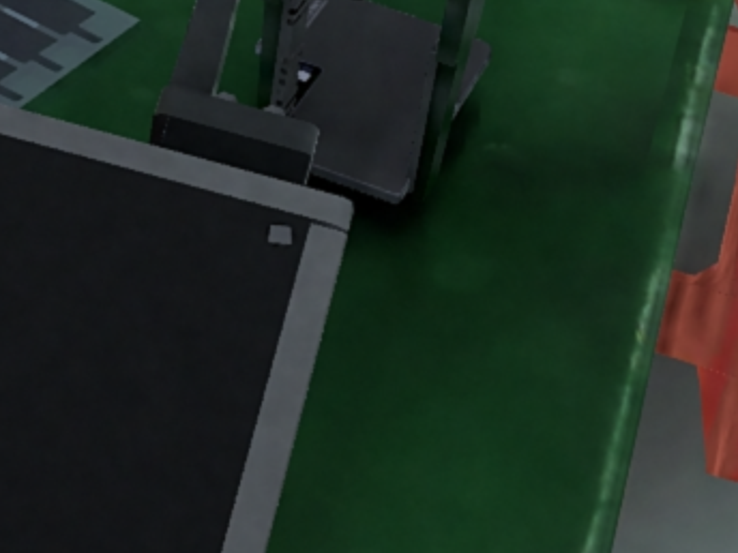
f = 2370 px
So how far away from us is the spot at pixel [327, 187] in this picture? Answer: Approx. 73.9cm.
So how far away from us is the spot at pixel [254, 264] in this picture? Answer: Approx. 36.1cm.
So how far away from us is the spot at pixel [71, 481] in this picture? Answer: Approx. 33.6cm.
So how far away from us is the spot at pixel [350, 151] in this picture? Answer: Approx. 72.0cm.
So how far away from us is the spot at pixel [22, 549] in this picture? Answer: Approx. 32.9cm.
